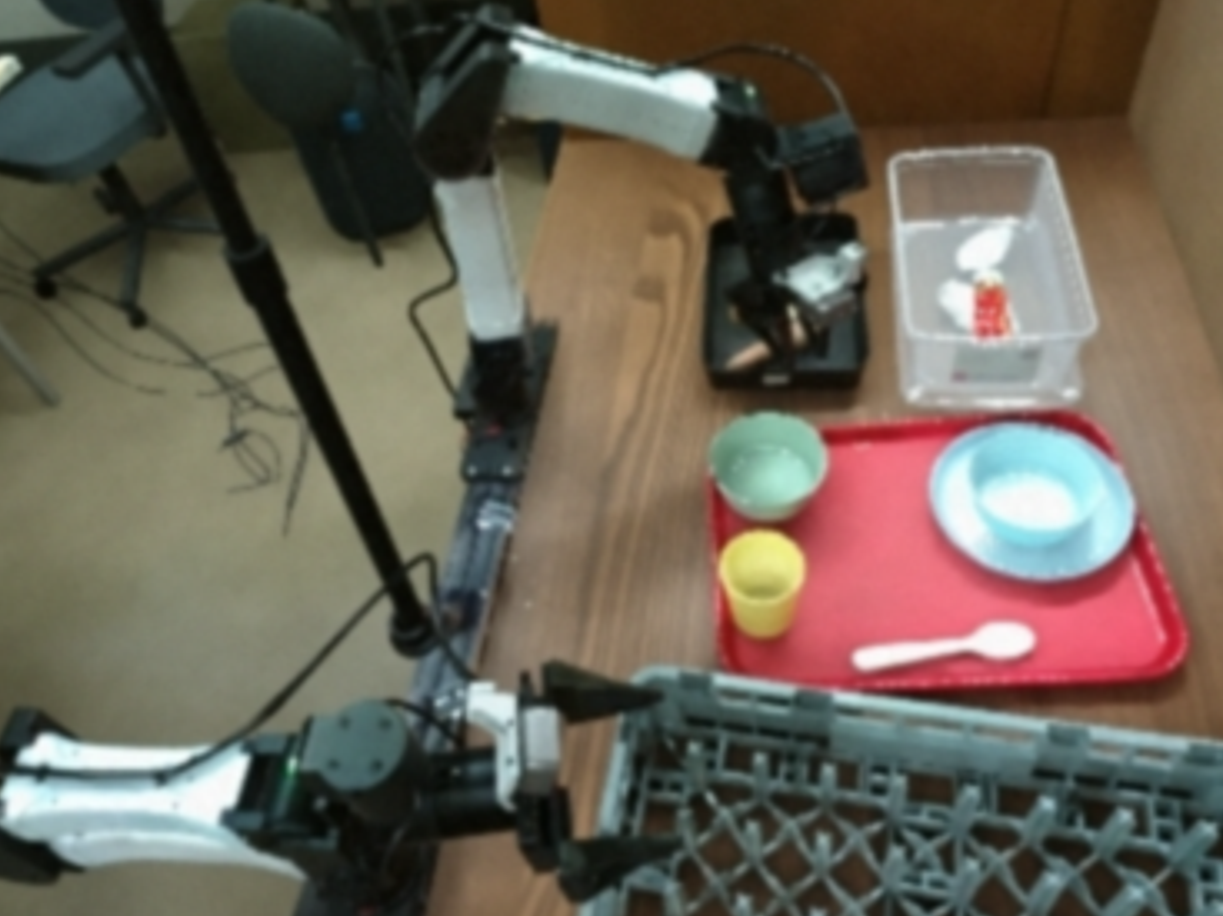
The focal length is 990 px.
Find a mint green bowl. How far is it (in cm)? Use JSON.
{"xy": [758, 467], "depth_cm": 105.9}
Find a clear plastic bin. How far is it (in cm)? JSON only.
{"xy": [1061, 324], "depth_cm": 109.1}
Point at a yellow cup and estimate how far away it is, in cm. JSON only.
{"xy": [751, 561], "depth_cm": 93.7}
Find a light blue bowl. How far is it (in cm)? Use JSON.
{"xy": [1008, 467], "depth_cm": 100.5}
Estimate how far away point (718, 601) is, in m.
0.949
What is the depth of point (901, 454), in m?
1.048
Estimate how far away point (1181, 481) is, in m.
0.985
